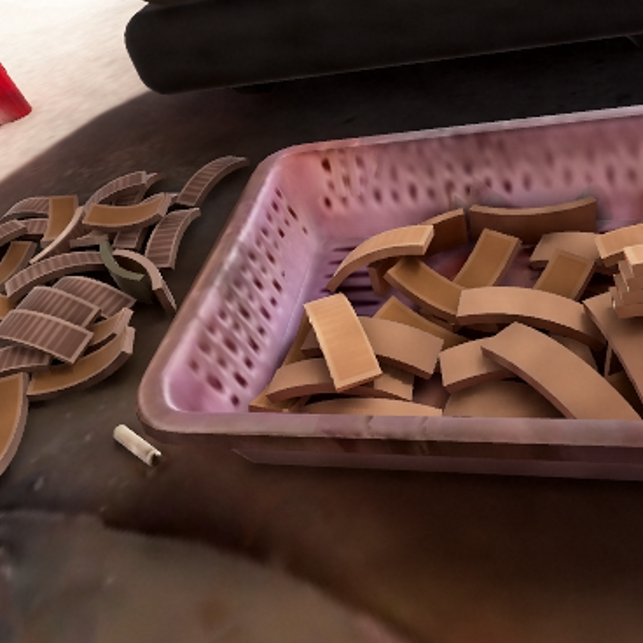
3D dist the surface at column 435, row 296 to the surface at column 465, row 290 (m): 0.016
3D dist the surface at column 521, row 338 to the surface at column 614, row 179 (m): 0.125
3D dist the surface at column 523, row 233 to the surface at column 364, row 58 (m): 0.204
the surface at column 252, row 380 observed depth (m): 0.304
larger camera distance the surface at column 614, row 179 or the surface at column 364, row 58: surface at column 364, row 58
